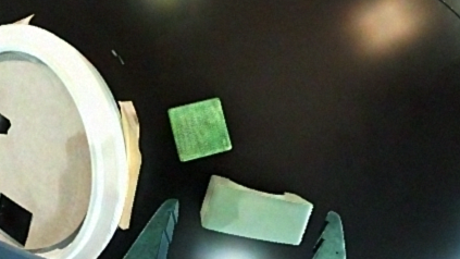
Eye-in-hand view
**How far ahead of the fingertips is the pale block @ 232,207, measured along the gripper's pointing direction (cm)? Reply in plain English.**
In the pointing direction, the distance still to close between the jaws and the pale block @ 232,207 is 0.9 cm.

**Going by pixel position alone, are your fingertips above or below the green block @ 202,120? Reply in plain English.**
The fingertips appear below the green block @ 202,120 in the photo.

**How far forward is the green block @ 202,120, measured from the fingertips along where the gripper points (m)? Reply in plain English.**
The along-axis distance from the fingertips to the green block @ 202,120 works out to 0.039 m.

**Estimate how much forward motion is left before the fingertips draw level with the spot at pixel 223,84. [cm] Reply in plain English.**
Only counting the approach direction, the spot at pixel 223,84 is forward of the fingertip plane by 7.8 cm.

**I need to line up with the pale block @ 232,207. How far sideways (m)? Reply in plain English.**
Measured sideways from the fingers, the position of the pale block @ 232,207 is 0.013 m right.

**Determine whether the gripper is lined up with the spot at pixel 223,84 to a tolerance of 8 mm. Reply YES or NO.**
NO.

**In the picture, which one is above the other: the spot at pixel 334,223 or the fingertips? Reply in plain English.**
The fingertips appear above the spot at pixel 334,223 in the picture.

